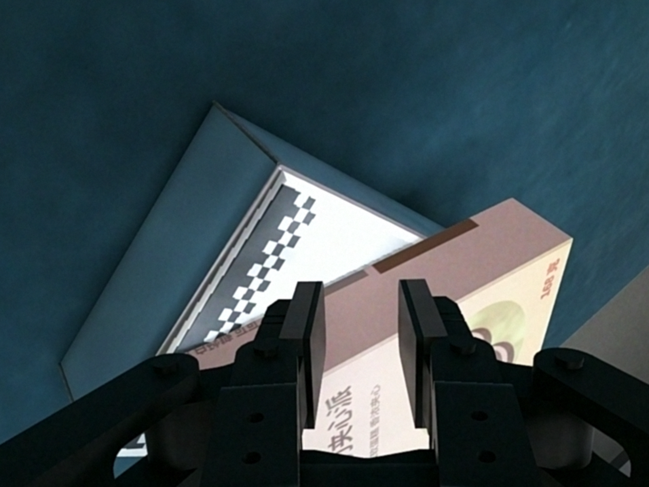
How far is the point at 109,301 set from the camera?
219 millimetres

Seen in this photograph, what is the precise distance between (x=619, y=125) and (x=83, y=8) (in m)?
0.325

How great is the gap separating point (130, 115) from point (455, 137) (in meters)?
0.161

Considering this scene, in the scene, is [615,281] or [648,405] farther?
[615,281]

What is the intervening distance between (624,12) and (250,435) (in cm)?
31.9

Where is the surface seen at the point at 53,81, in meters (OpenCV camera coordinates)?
(-0.081, -0.048, 0.176)

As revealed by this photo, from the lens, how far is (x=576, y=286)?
0.474 meters

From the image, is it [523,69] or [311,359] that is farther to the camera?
[523,69]

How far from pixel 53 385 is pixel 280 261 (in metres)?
0.117

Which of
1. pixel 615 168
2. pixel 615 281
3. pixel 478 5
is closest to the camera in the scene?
pixel 478 5

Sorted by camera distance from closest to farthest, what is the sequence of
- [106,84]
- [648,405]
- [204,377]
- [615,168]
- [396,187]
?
[648,405], [204,377], [106,84], [396,187], [615,168]

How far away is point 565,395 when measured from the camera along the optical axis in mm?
99

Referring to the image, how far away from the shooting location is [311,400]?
4.93 inches

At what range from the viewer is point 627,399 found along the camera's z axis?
93 mm

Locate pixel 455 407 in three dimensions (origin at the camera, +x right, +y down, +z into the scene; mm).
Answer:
(19, 24, 84)

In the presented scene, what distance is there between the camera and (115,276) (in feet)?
0.726

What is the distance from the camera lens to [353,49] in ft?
0.748

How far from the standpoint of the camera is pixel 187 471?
11.1 centimetres

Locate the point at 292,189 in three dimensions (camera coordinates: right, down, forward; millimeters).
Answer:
(-10, -17, 182)

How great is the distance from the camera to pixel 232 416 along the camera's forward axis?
0.277 ft

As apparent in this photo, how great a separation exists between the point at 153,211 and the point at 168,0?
0.239 feet

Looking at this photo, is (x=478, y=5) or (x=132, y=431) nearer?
(x=132, y=431)

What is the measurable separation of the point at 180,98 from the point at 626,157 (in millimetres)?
323
